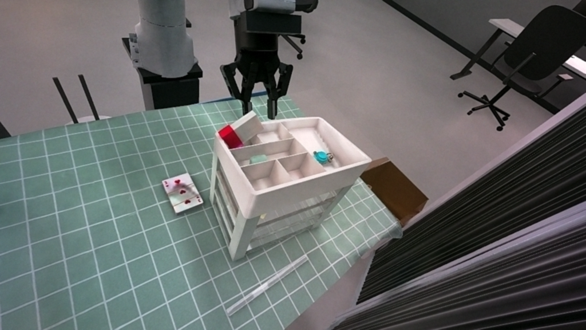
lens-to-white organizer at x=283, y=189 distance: 33cm.
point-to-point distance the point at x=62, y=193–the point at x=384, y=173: 132cm.
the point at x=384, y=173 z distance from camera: 140cm.
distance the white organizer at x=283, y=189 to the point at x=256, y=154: 11cm.
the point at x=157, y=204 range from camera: 51cm.
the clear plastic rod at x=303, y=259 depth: 52cm.
